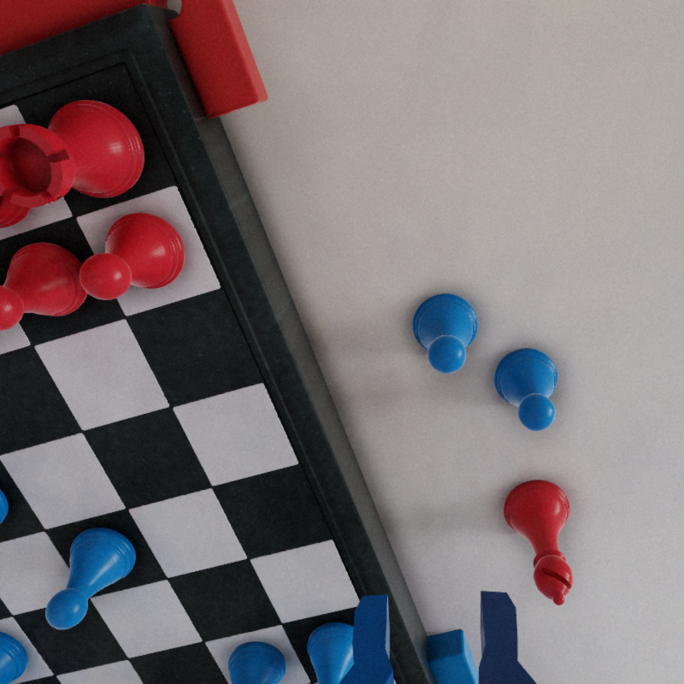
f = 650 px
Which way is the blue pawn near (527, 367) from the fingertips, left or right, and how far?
1.2 in right, approximately.
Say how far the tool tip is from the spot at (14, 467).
Something like 3.8 in.
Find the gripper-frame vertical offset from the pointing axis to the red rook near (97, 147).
The gripper's vertical error to the red rook near (97, 147), expressed in its own frame, is 2.9 in up.
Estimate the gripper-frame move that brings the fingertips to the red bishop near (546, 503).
It's 1.5 in right, 0.6 in down and 2.0 in forward in the gripper's frame.
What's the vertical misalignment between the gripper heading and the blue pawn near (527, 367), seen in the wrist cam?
You need 0.9 in up.
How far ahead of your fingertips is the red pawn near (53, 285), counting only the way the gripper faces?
About 1.3 in.
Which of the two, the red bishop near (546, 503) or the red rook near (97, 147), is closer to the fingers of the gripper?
the red bishop
